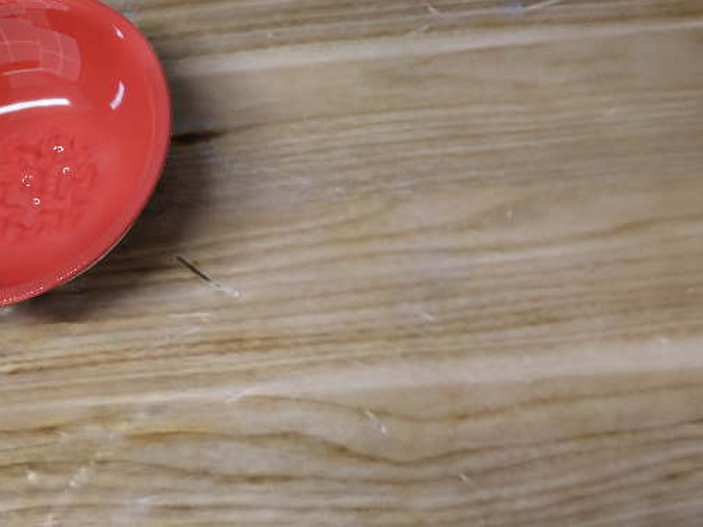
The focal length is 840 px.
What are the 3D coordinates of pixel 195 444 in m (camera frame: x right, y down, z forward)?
(-0.070, 0.081, 0.371)

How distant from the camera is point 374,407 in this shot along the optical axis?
0.371 m

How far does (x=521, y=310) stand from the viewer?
38.3cm

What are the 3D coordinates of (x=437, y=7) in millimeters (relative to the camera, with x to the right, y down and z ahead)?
(45, -134, 451)

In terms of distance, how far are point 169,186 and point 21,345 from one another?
10.5cm

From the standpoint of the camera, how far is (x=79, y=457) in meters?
0.372

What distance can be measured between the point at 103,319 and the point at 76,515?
9.1 cm

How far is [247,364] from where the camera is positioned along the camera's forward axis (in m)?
0.383

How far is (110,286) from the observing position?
40.4 cm

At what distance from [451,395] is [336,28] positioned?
0.205 meters

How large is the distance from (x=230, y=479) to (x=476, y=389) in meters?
0.115

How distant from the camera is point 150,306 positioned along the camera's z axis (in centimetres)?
39.8

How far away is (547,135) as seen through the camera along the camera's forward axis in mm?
417

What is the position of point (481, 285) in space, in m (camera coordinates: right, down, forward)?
(0.059, 0.010, 0.389)

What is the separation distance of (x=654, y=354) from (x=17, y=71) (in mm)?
337

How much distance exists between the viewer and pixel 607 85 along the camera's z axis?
42.5 cm

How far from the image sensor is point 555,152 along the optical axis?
0.413m

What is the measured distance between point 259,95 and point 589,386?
0.218 meters
